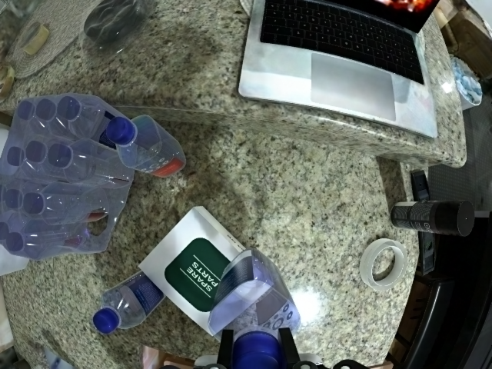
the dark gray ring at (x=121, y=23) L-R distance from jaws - 20.8 cm to the left
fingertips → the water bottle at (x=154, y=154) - 22.9 cm
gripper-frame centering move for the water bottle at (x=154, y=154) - 11.9 cm to the left, then 14.8 cm up
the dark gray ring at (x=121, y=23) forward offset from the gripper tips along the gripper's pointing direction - 10.7 cm
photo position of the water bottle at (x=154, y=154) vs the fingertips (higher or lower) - higher
